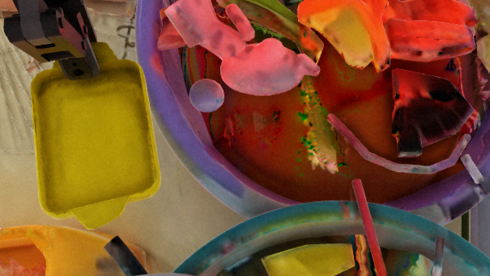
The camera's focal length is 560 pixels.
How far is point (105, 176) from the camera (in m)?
0.35
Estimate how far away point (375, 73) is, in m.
0.42
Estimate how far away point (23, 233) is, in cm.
45.8
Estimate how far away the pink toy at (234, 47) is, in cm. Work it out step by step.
Actual size ≈ 10.4 cm
Edges: (173, 3), (292, 88)
Apparent size = √((292 - 173)² + (88 - 3)²) = 146 px
Depth = focal length × actual size / apparent size = 560 × 10.4 / 146 = 39.9 cm
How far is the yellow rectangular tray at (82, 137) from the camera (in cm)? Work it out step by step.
Actual size ≈ 7.5 cm
Edges: (34, 145), (152, 126)
Apparent size = √((152 - 34)² + (145 - 126)²) = 120 px
Depth = focal length × actual size / apparent size = 560 × 7.5 / 120 = 35.0 cm
